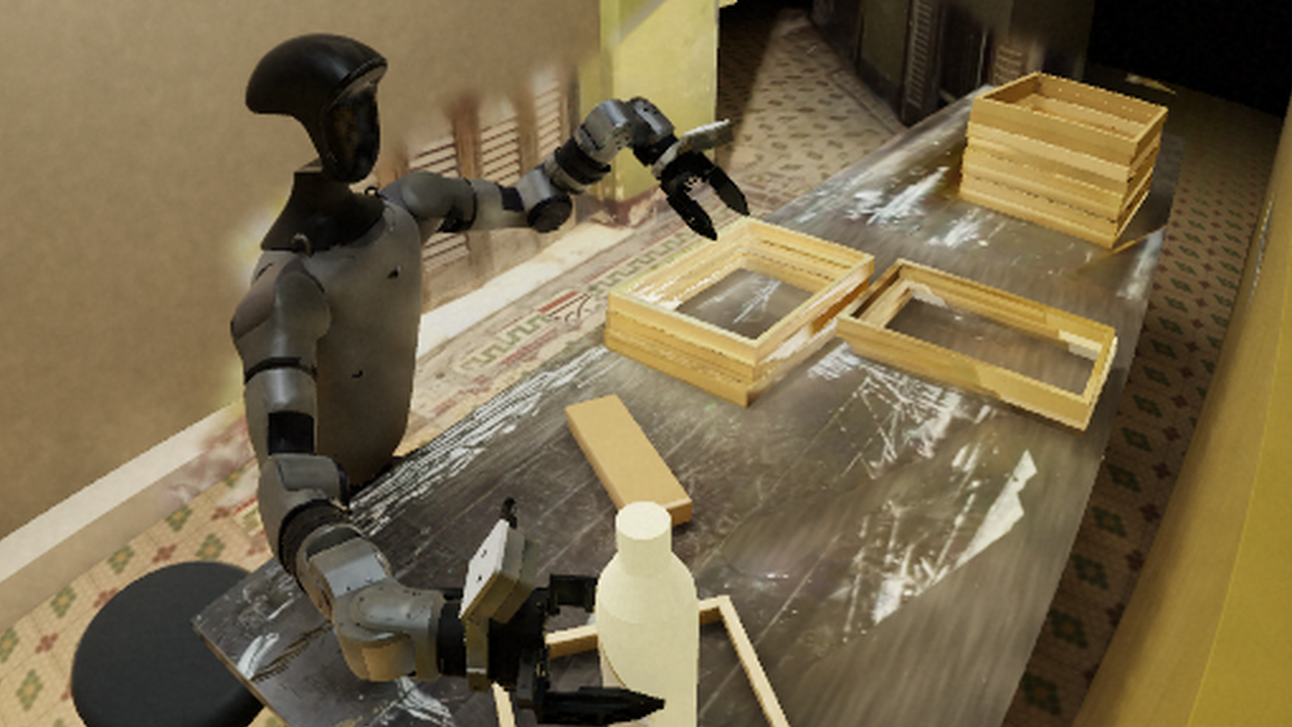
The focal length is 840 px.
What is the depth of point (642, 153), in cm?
100.0
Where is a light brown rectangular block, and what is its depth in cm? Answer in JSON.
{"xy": [606, 444], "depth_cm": 85.4}
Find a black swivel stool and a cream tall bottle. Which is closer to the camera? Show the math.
Black swivel stool: at (135, 642), depth ~ 91.5 cm
Cream tall bottle: at (647, 629), depth ~ 46.8 cm
Depths: 46.8 < 91.5
Answer: cream tall bottle
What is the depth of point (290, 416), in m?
0.634
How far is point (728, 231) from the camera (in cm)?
118.4
